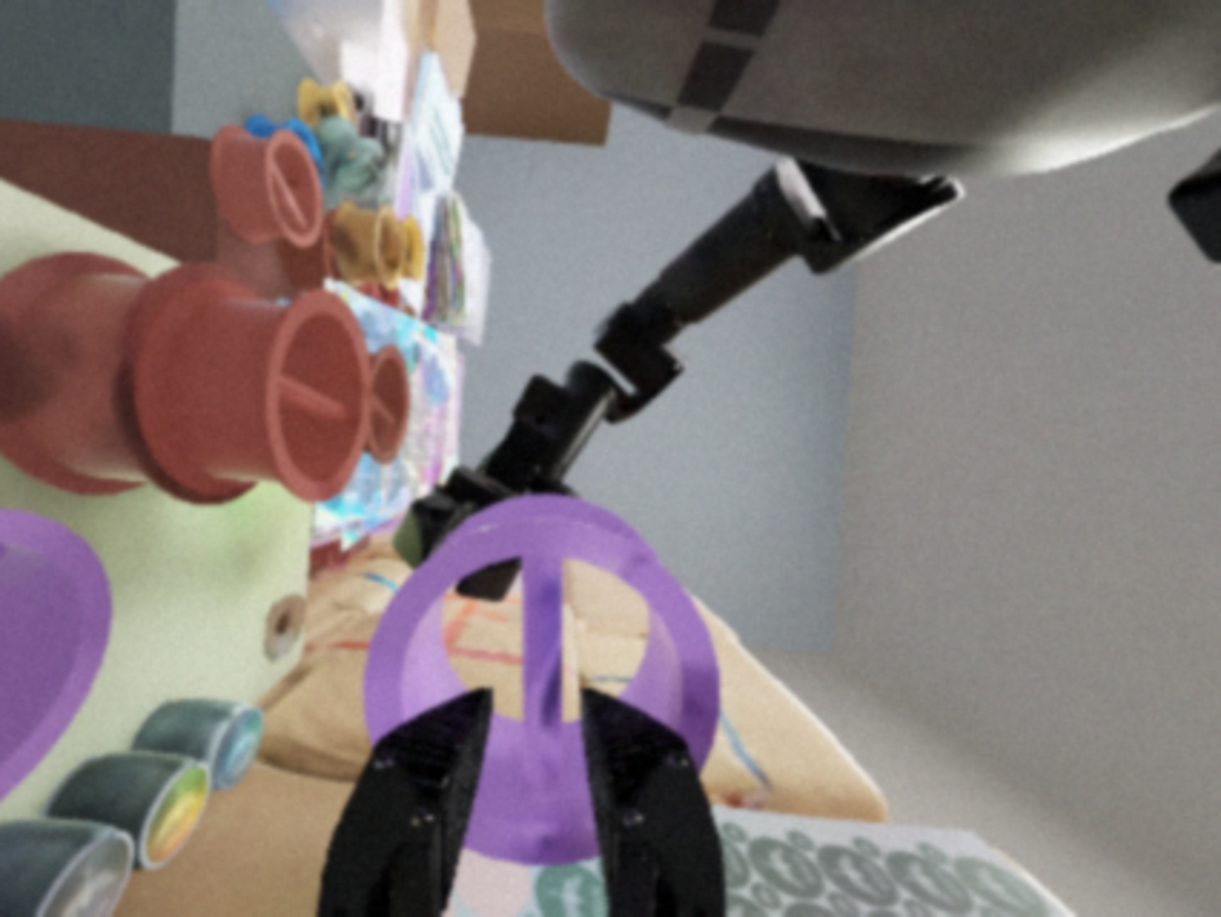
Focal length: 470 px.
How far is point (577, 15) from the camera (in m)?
0.21
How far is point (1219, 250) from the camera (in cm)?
26.1
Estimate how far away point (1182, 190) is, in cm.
26.0
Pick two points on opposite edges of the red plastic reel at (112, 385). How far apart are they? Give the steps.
Real size ~ 14.6 cm
Opposite edges: (103, 495), (124, 261)
Apparent size = sqrt((124 - 103)**2 + (495 - 261)**2) = 235 px
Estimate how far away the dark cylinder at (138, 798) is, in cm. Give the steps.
Real size ~ 8.1 cm
Opposite edges: (80, 764), (192, 830)
Apparent size = sqrt((192 - 80)**2 + (830 - 764)**2) = 130 px
Distance from the camera = focal length * real size / apparent size = 470 * 8.1 / 130 = 29.3 cm
